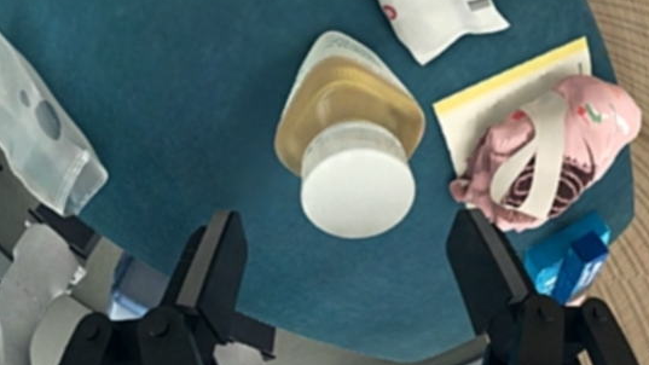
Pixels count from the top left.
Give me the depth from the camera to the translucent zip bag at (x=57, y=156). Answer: 19.6 cm
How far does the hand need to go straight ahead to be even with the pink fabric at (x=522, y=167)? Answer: 10.2 cm
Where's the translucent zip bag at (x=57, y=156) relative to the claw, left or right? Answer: Left
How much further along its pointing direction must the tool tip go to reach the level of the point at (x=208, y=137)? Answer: 17.9 cm
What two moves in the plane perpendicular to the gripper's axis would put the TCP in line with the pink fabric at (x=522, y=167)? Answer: 15.7 cm to the right; 3.9 cm down
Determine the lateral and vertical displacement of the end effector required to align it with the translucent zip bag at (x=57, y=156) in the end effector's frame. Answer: 27.9 cm to the left; 2.8 cm down
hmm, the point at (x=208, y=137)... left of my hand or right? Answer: Left
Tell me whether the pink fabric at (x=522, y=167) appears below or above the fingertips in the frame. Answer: Above
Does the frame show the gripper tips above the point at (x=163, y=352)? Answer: Yes
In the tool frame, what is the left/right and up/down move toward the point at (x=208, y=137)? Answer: 12.8 cm to the left; 5.1 cm down
